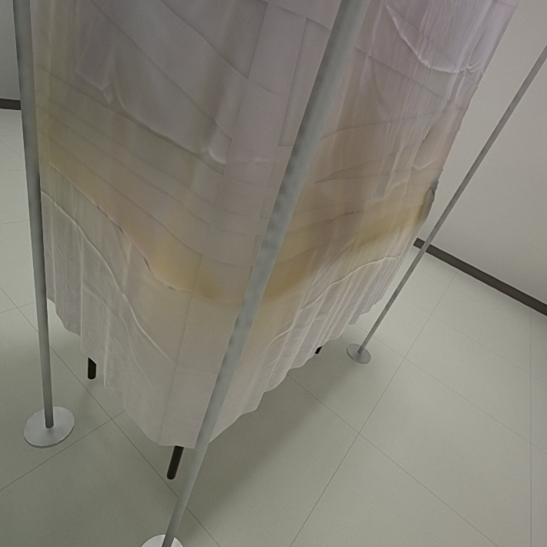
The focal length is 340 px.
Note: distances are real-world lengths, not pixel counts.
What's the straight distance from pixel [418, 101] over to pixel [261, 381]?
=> 649 mm
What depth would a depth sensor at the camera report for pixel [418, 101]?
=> 699 mm
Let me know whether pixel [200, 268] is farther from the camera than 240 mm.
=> yes
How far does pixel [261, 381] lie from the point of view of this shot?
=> 691 mm
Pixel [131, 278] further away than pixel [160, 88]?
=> yes
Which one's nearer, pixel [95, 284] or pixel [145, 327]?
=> pixel [145, 327]
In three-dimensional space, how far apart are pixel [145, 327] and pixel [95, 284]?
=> 177 mm
